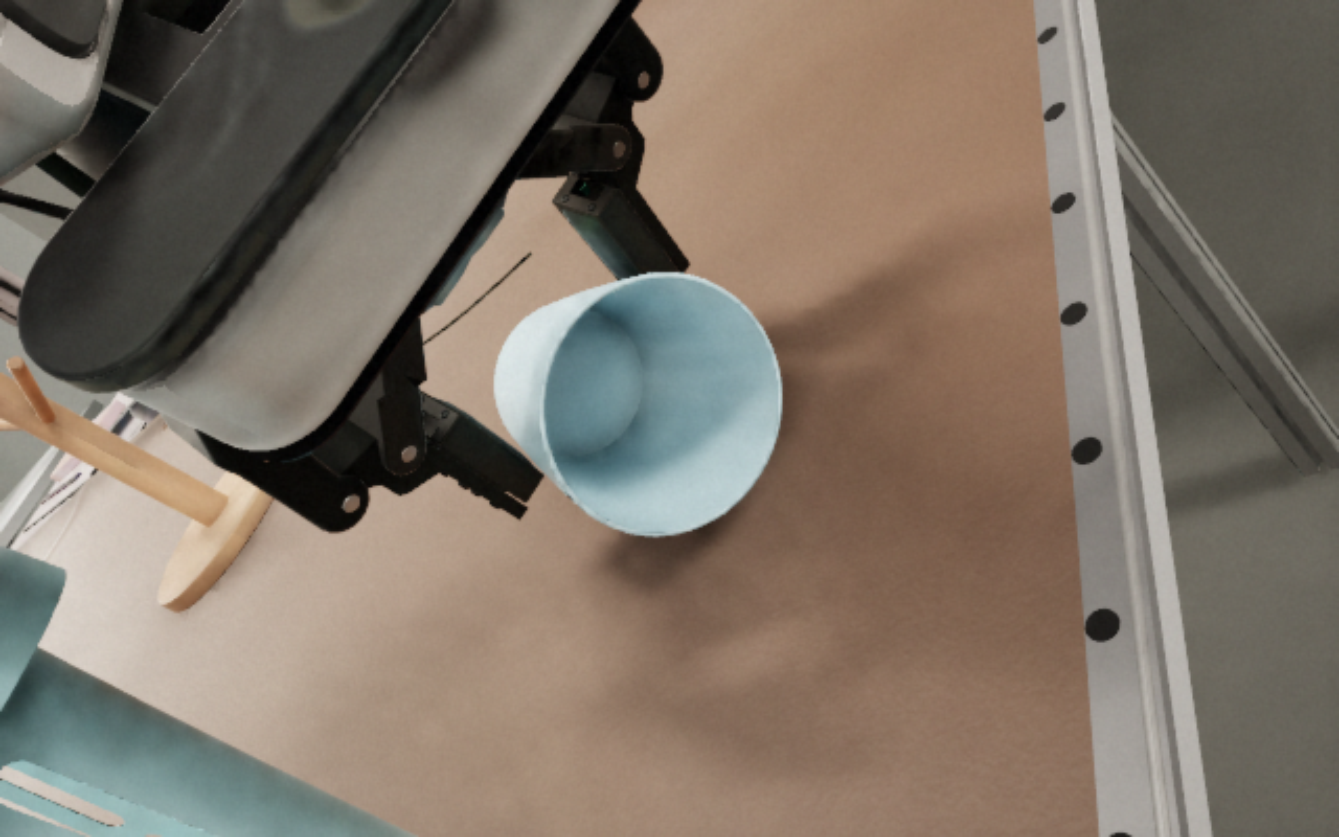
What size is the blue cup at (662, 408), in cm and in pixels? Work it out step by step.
Actual size ~ 7.4 cm
Edge pixels: (562, 299), (742, 495)
Size in pixels = sqrt((742 - 562)**2 + (495 - 299)**2) = 266 px
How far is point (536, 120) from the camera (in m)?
0.148
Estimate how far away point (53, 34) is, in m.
0.107
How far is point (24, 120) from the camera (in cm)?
10.3
